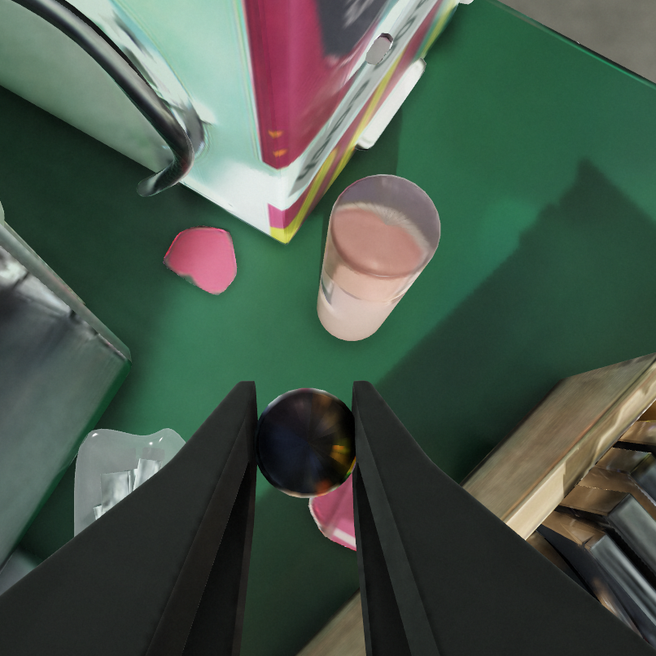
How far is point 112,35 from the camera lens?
0.20 meters

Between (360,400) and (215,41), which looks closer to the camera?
(360,400)

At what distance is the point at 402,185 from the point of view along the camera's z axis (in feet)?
0.66

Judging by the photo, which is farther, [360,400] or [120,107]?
[120,107]

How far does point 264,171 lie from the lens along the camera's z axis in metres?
0.24

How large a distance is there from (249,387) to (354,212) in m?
0.10

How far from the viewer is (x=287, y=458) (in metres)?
0.11

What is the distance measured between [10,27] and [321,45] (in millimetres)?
145

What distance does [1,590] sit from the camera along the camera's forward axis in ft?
0.96

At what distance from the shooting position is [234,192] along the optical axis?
29.1 cm

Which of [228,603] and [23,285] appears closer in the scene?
[228,603]

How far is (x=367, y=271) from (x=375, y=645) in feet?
0.39

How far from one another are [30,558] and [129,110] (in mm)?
209

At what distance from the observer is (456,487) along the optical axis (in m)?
0.08

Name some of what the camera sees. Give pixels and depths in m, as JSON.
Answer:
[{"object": "black cable", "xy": [74, 24], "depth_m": 0.173}, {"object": "pink bottle", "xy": [356, 285], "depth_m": 0.209}, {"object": "pink sticker", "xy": [203, 267], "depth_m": 0.323}, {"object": "dark-capped tube", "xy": [317, 448], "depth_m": 0.108}]

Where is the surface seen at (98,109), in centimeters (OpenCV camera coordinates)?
(-10.7, -10.2, 28.5)

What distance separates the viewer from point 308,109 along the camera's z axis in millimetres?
214

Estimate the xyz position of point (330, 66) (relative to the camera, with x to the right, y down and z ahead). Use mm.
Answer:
(1, -87, 203)
